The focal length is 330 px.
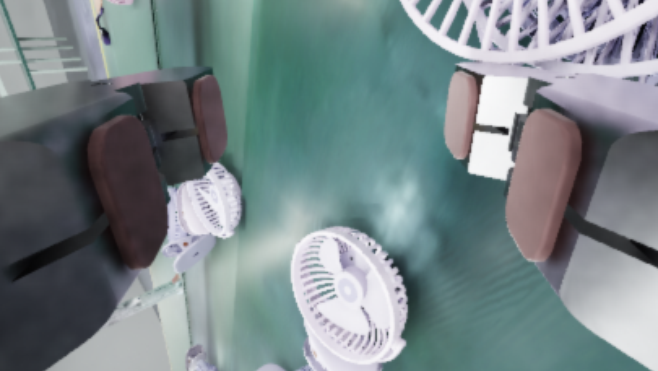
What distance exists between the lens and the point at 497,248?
9.86 inches

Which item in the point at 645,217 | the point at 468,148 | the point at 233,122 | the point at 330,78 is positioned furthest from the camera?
the point at 233,122

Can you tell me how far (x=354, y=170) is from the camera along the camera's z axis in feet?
1.14

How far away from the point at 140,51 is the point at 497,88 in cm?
88.8

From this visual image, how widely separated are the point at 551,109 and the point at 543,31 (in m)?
0.07

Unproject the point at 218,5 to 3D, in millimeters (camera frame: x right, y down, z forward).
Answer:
(-150, -250, 480)

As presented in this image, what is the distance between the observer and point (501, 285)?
0.844ft

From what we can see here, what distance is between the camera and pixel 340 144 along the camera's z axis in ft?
1.16

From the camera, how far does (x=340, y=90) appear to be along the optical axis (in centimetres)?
33.0

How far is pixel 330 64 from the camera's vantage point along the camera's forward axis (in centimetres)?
33.0

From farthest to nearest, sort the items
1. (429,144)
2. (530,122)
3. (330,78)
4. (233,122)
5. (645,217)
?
(233,122) > (330,78) > (429,144) > (530,122) > (645,217)

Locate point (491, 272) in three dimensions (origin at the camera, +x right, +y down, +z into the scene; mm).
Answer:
(133, 70, 261)

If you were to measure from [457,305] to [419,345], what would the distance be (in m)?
0.09

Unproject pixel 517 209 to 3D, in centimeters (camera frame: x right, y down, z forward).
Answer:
(4.4, 0.5, 7.4)

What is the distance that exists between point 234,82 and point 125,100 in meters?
0.47

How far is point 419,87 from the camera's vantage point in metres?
0.26

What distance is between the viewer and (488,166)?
0.11 metres

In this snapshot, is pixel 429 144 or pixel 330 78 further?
pixel 330 78

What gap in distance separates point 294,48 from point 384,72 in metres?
0.13

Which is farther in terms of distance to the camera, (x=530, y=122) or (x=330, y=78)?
(x=330, y=78)

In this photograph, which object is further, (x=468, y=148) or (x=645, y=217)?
(x=468, y=148)

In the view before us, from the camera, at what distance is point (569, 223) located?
5.7cm

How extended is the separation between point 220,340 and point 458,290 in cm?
103.2
